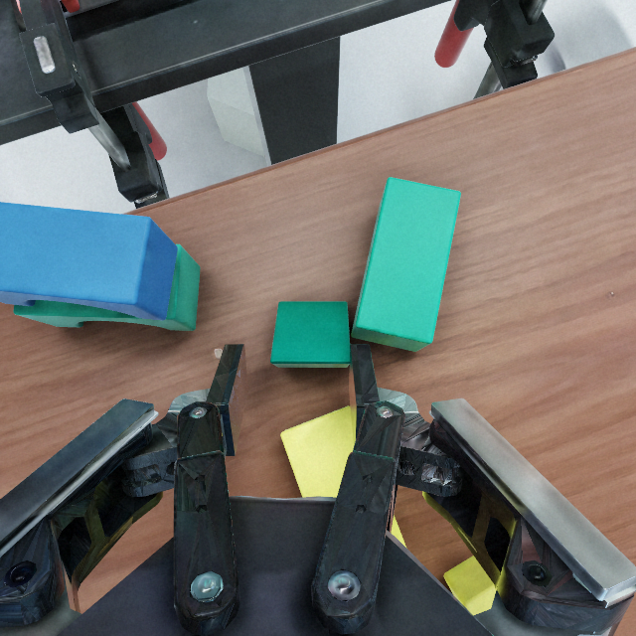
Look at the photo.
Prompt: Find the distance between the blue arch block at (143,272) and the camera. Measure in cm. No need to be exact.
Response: It's roughly 15 centimeters from the lens.

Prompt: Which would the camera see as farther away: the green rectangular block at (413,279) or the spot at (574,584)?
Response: The green rectangular block at (413,279) is more distant.

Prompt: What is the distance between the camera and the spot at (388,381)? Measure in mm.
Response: Its depth is about 201 millimeters.

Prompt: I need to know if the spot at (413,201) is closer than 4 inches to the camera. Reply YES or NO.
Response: NO.

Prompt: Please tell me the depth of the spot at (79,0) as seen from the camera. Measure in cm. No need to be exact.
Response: 25 centimeters.

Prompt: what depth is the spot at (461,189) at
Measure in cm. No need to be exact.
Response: Depth: 22 centimeters.

